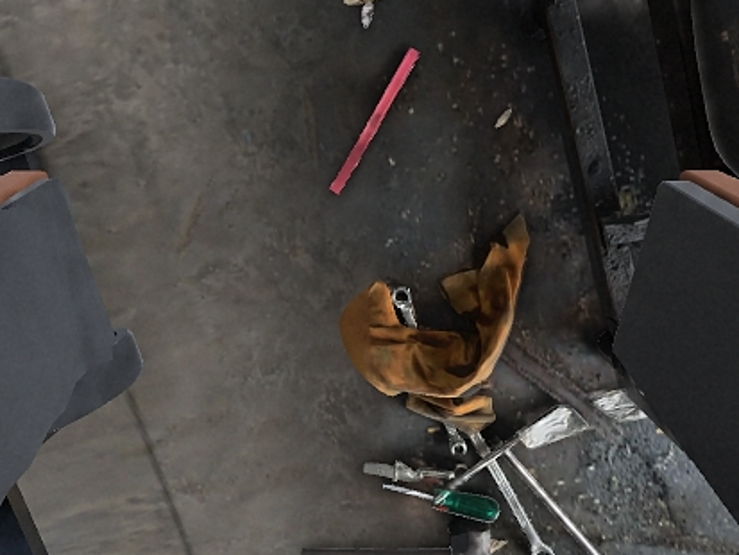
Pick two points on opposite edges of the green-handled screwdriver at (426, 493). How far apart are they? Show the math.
Physical span ≈ 13.6 cm
Opposite edges: (383, 483), (498, 512)
Span in pixels = √((498 − 383)² + (512 − 483)²) = 119 px
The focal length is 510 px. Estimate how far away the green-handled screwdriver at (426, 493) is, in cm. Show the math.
Depth = focal length × physical span / span in pixels = 510 × 13.6 / 119 = 58.3 cm
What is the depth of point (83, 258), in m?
0.067
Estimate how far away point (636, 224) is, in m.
0.459
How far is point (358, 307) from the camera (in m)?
0.576
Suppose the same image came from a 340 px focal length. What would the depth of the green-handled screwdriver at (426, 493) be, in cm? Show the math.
Depth = focal length × physical span / span in pixels = 340 × 13.6 / 119 = 38.9 cm
